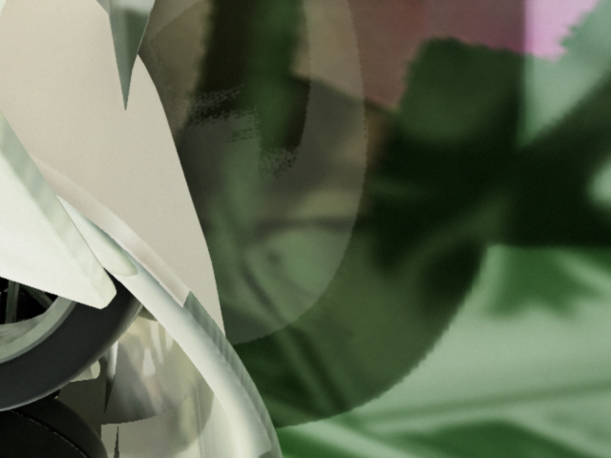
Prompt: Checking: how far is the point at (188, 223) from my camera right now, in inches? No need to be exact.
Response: Around 4 inches.

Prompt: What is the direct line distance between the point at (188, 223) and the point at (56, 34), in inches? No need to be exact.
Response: 1 inch

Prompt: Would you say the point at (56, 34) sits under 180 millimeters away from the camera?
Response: yes

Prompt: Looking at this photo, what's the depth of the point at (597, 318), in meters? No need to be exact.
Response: The depth is 0.13 meters.

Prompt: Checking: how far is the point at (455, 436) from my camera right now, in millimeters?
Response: Looks like 152 millimeters.

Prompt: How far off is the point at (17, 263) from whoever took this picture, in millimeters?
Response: Looks like 66 millimeters.

